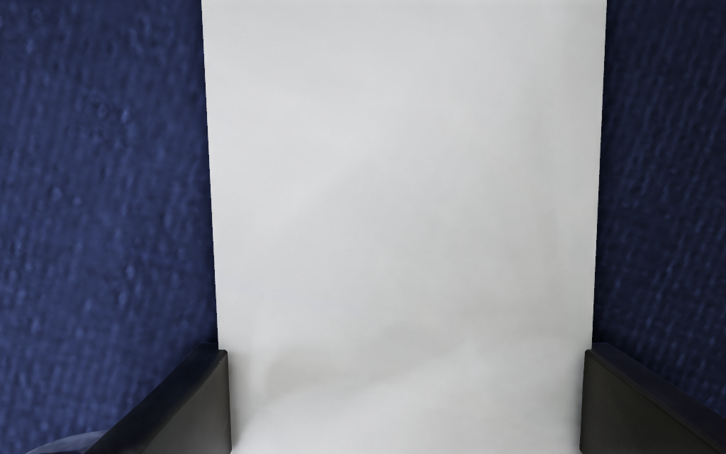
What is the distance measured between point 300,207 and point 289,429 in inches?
1.79

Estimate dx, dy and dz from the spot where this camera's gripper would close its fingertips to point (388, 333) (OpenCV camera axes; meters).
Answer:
(-0.003, -0.013, -0.015)

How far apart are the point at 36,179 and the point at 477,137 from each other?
0.09 metres

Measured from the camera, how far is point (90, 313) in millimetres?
84

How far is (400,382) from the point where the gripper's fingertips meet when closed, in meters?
0.01

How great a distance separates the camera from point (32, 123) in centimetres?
8.0

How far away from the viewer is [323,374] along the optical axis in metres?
0.08

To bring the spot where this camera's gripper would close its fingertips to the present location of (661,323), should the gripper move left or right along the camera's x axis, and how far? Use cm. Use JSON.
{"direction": "right", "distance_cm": 5.5}

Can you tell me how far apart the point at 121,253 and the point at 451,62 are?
0.08 meters

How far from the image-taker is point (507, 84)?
7.3 cm

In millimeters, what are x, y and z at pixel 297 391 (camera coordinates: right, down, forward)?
(-13, 33, 79)

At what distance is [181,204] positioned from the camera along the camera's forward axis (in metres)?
0.08

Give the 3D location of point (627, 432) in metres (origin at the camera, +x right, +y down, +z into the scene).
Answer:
(0.044, 0.035, 0.065)

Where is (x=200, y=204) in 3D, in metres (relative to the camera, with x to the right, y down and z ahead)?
(-0.034, -0.005, 0.081)

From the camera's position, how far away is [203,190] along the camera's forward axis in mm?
81

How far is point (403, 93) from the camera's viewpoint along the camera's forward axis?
0.240 feet

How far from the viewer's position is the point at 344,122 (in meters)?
0.07

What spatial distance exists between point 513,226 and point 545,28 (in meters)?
0.04

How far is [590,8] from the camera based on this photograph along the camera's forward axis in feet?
0.24

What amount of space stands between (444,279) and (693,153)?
0.06 metres

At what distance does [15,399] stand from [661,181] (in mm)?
146
